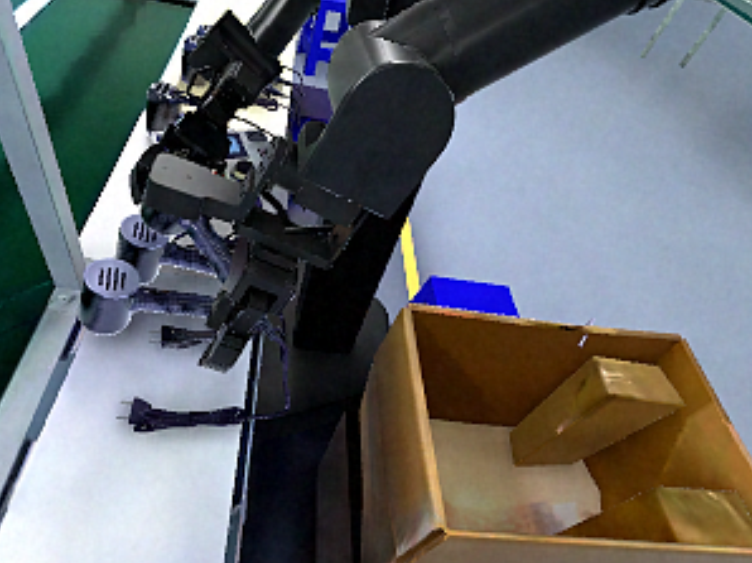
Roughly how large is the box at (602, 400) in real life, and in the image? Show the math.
True size ≈ 34.2 cm
Endpoints: (512, 449), (661, 369)
Size in pixels = √((661 - 512)² + (449 - 369)²) = 169 px
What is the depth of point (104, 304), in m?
0.61
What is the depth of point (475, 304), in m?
1.30
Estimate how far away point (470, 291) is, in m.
1.33
